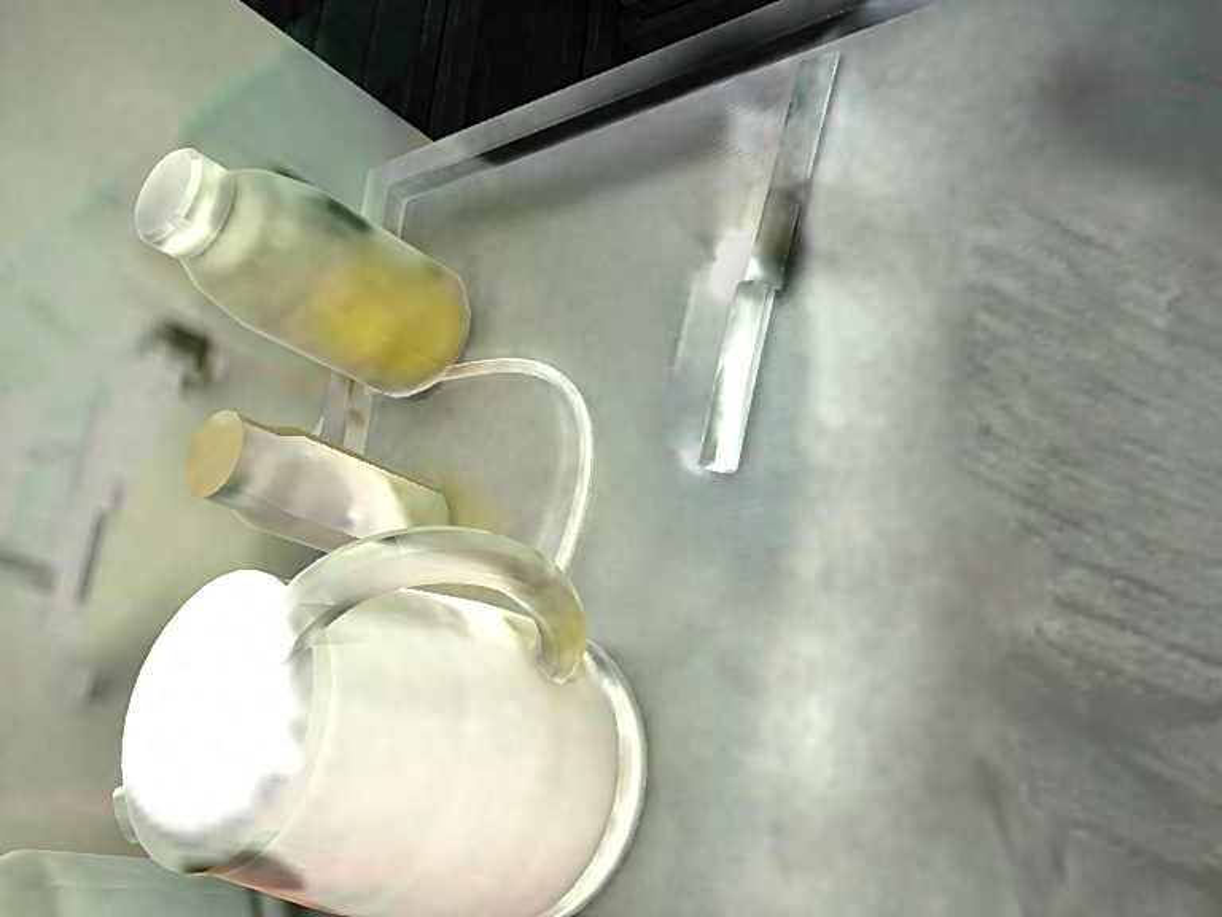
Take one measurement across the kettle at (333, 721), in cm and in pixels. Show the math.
Actual size ~ 22.8 cm
Opposite edges: (126, 721), (616, 721)
Size in pixels = 616 - 126 = 490 px
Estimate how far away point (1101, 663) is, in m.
0.493
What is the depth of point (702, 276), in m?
0.698
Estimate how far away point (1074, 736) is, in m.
0.490
